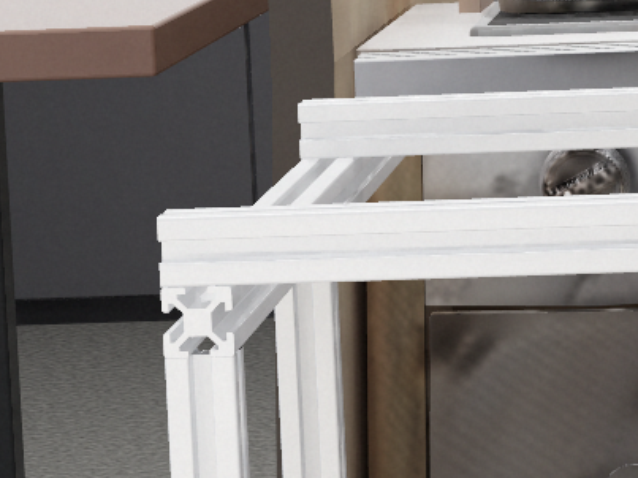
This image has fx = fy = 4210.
Seen from the camera, the point at (577, 166) lies at a depth of six feet.
From the viewpoint of this photo, the point at (11, 431) is nine feet away.
The camera depth at the silver mesh basket at (518, 0) is six feet.
Comparing how far the point at (364, 7) and the point at (599, 231) are from the camera, the nearer is the point at (599, 231).
